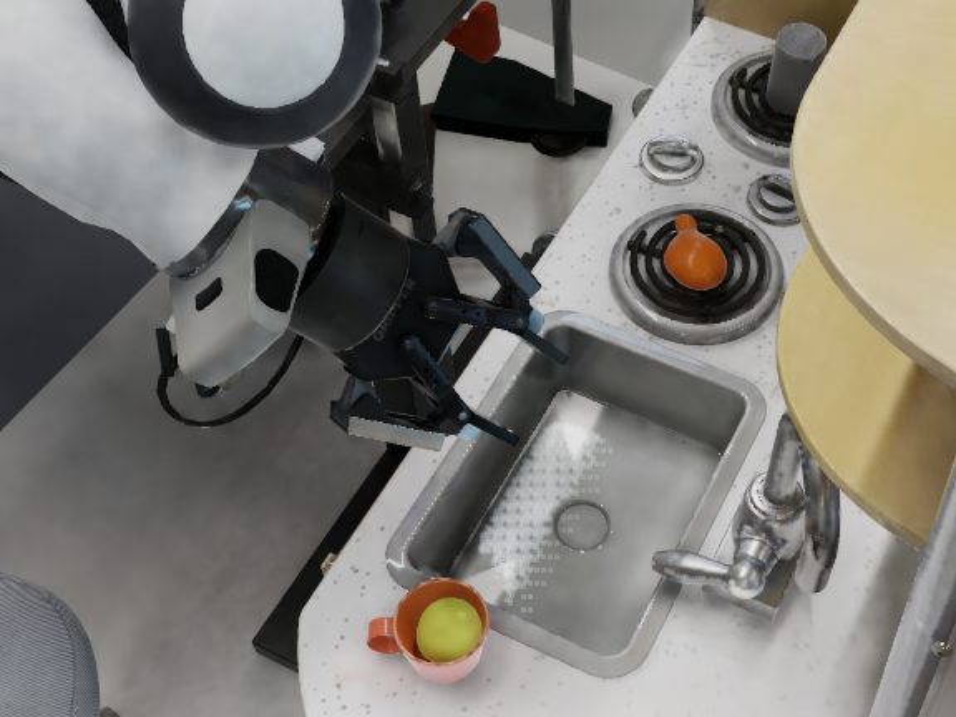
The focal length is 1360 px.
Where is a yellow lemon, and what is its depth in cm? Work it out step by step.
Pixel: (450, 628)
Edges: (417, 629), (480, 629)
Size in the image = 480 − 417 = 63 px
Physical size ≈ 3.8 cm
Depth = focal length × physical size ÷ size in the image = 1360 × 3.8 ÷ 63 = 82.0 cm
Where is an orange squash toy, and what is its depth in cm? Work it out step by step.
Pixel: (697, 251)
Edges: (670, 274), (710, 239)
Size in the image = √((710 − 670)² + (274 − 239)²) = 53 px
Physical size ≈ 4.1 cm
Depth = focal length × physical size ÷ size in the image = 1360 × 4.1 ÷ 53 = 105.2 cm
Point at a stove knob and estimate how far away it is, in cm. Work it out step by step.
Pixel: (666, 150)
Edges: (647, 155), (698, 155)
Size in the image = 698 − 647 = 51 px
Physical size ≈ 4.2 cm
Depth = focal length × physical size ÷ size in the image = 1360 × 4.2 ÷ 51 = 112.0 cm
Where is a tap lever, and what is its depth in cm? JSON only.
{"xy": [674, 563], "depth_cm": 86.1}
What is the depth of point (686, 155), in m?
1.104
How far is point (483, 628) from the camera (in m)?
0.832
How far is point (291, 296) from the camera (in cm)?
63.9
